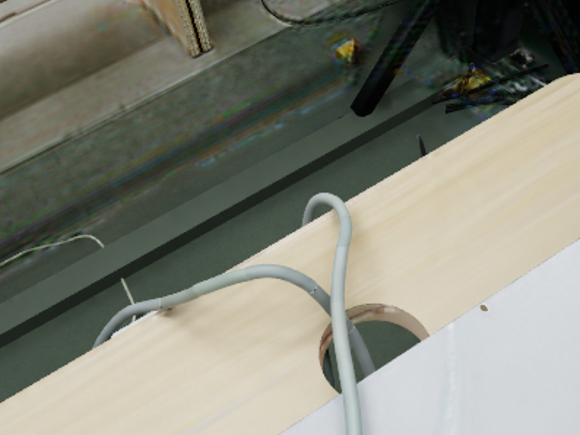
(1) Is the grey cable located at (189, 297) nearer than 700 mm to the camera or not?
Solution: Yes
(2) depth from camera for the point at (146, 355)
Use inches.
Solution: 13.3 in, roughly.
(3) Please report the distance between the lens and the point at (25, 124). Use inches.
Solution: Somewhere near 60.8 in.
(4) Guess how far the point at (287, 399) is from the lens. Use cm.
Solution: It's about 31.2 cm away.
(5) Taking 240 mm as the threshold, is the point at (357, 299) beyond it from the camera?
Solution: Yes
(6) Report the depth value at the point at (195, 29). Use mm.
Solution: Depth: 1577 mm.
